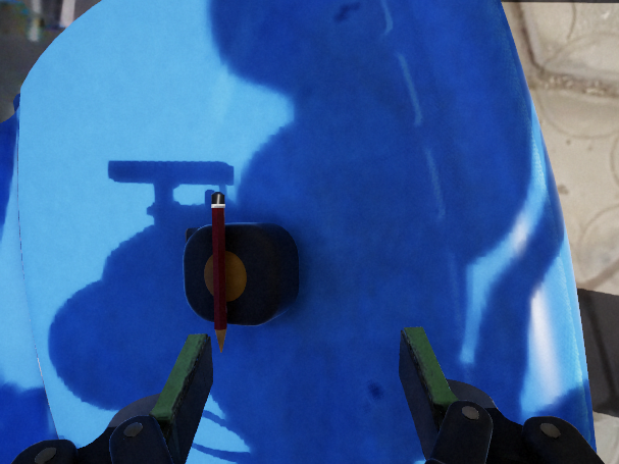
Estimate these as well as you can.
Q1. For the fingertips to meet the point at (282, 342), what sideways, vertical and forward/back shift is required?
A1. Travel 0.016 metres left, 0.056 metres down and 0.075 metres forward.

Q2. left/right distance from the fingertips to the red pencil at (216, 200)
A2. It's 0.050 metres left.

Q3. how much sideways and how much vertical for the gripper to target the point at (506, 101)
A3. Just 0.106 metres right and 0.092 metres up.

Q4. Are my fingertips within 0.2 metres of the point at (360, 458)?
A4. yes

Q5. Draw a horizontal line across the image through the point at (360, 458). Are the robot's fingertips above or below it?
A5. In the image, the robot's fingertips are above the point at (360, 458).

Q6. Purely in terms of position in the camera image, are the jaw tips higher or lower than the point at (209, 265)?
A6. The jaw tips are lower in the camera image.

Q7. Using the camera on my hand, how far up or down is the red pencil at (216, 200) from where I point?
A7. Looks like 0.040 metres up.

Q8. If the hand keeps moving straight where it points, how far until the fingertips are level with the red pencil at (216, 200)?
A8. Something like 0.074 metres.

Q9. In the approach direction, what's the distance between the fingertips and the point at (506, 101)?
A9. About 0.072 metres.

